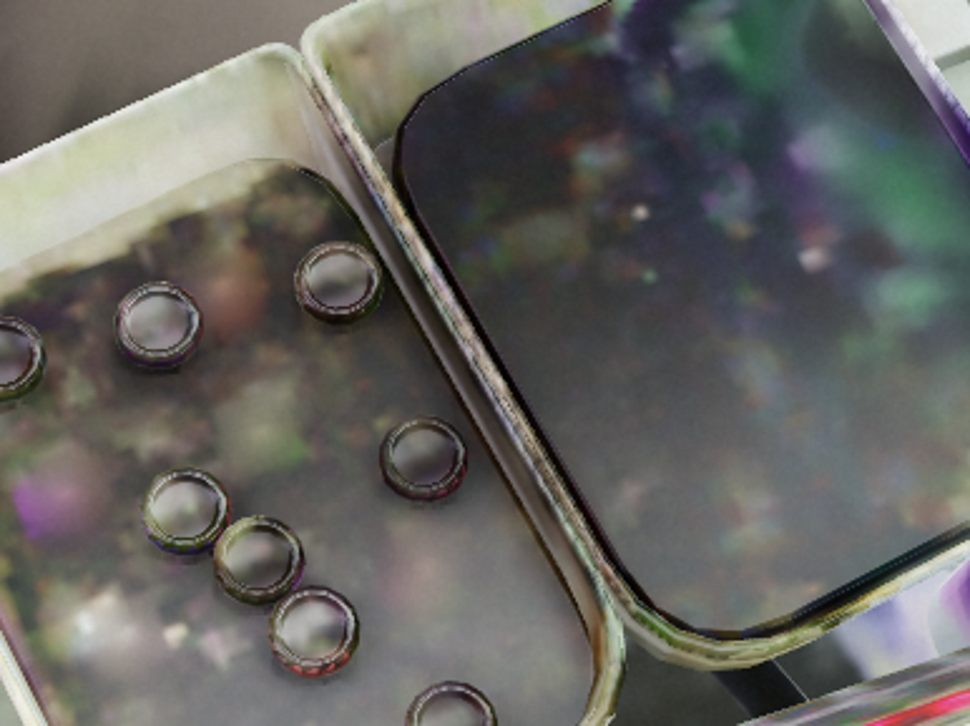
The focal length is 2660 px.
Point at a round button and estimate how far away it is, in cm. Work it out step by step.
Location: (438, 453)
Edge pixels: (424, 414), (424, 502)
Size in the image = 502 − 414 = 88 px
True size ≈ 1.4 cm
Distance = focal length × true size / size in the image = 2660 × 1.4 / 88 = 42.3 cm
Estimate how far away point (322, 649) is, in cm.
39.8
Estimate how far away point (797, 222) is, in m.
0.419
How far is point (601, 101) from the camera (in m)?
0.425
